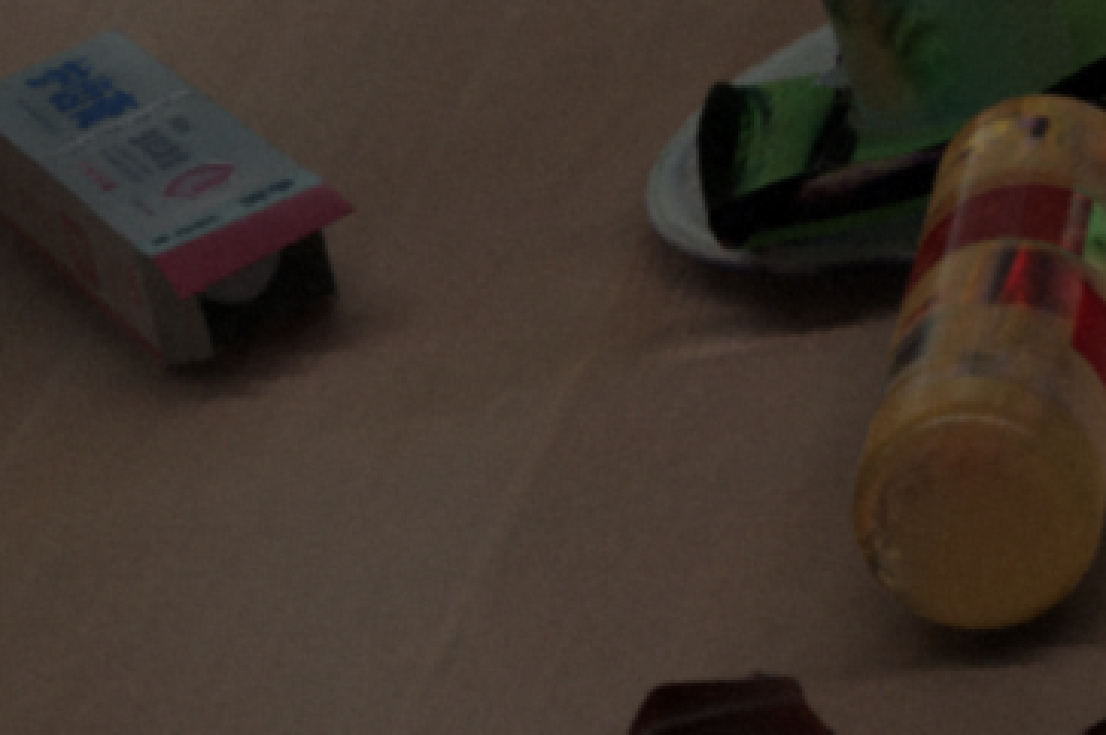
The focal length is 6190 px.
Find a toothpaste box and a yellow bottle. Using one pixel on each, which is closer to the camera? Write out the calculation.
Toothpaste box: at (141, 195), depth: about 185.9 cm
Yellow bottle: at (1052, 369), depth: about 152.3 cm
Comparison: 152.3 < 185.9
Closer to the camera: yellow bottle
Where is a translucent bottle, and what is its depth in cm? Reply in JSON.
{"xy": [961, 37], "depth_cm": 175.5}
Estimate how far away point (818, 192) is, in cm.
170.1
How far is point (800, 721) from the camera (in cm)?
144.4
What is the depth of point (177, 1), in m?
2.141
